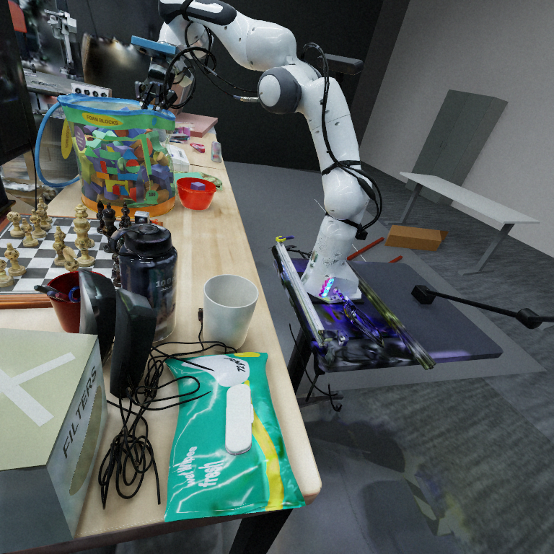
### How far into the scene is pixel x=195, y=195, counting from the camera in centimetres? Digits only.
103.0

### How far into the scene is pixel x=92, y=376, counting from the camera in centimetres? Digits only.
34.3

### How far into the scene is the white cup at x=229, y=316, counting from the camera in centimetres? Digits only.
51.0

### How far into the scene is pixel x=60, y=484, counting from the camera in centimetres? Digits only.
27.2

### How far into the scene is pixel x=30, y=526, counting from the camera in centimetres? Digits only.
28.3

### How far into the scene is pixel x=195, y=433, counting from the camera in centimetres? Digits only.
40.7

### Quick one: depth of pixel x=153, y=530 in centimetres? Digits only.
35.2

